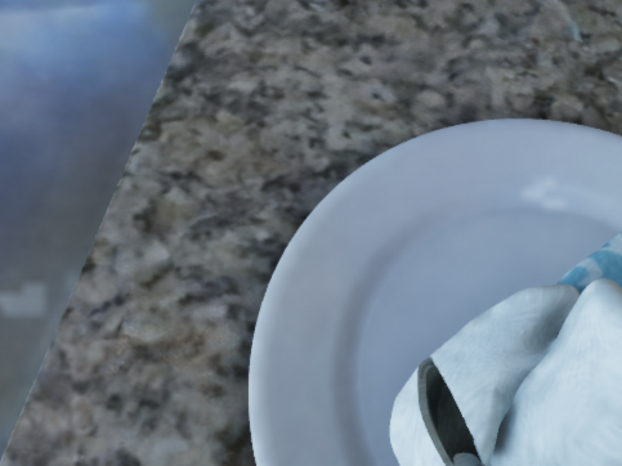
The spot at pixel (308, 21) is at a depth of 30.0 cm.
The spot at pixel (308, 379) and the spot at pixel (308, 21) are 15.1 cm apart.
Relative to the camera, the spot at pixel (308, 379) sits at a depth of 22.7 cm.
